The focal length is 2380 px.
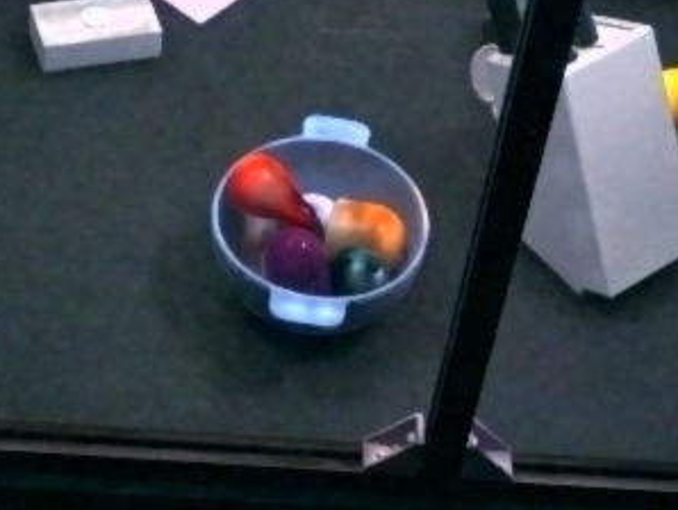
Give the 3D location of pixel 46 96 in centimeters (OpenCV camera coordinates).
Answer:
(-17.2, -9.3, 140.8)

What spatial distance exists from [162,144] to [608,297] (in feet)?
0.90

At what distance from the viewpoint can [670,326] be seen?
134.8 centimetres

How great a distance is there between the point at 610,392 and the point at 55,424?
30.8 centimetres

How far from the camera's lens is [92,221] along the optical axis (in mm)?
1347

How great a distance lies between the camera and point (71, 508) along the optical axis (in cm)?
123.7

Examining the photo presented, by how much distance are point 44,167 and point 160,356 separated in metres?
0.15

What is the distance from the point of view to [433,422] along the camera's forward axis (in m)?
1.20

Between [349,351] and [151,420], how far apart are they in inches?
4.73

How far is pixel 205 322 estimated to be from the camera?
1309mm

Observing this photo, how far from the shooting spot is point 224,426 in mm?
1263

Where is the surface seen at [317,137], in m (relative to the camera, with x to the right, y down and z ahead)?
(-0.012, -0.066, 1.335)

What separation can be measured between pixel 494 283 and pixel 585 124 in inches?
7.94

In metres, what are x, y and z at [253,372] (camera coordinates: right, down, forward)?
(-0.046, 0.064, 1.290)

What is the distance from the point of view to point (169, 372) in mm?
1283

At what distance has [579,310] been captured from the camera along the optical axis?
4.420 feet

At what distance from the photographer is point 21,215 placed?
1.34 meters

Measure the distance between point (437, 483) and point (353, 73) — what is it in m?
0.32
